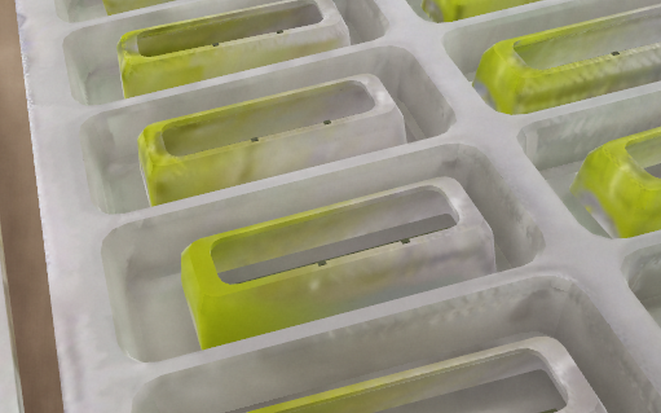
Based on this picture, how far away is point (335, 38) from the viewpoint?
11.17 inches

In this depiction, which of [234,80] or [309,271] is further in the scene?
[234,80]

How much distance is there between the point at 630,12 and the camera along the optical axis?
0.280 m

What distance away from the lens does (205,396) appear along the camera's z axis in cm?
18.8

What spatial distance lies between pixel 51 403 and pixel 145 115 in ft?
0.308

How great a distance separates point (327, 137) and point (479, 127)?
40 mm

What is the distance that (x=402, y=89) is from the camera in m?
0.274

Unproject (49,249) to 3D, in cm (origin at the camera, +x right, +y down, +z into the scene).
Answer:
(-7.1, 1.1, 21.0)

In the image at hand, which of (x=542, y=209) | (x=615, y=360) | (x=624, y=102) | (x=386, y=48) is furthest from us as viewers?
(x=386, y=48)

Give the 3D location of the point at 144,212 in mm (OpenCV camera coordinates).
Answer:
(-48, 2, 219)

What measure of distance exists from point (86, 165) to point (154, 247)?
0.111 feet

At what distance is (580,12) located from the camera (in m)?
0.287

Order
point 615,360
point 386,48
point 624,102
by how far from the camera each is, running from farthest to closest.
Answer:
point 386,48
point 624,102
point 615,360

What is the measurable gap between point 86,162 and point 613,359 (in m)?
0.143

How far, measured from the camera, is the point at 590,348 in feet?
0.642

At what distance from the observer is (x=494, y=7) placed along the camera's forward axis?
0.299m

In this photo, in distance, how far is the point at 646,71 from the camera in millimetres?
267

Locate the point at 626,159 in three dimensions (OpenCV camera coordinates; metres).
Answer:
(0.073, -0.011, 0.230)

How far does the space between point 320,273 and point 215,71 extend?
0.101 m

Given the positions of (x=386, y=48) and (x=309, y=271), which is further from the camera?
(x=386, y=48)

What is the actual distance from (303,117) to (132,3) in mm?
86

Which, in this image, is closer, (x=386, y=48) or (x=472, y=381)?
(x=472, y=381)

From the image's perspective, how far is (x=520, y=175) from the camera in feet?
0.740
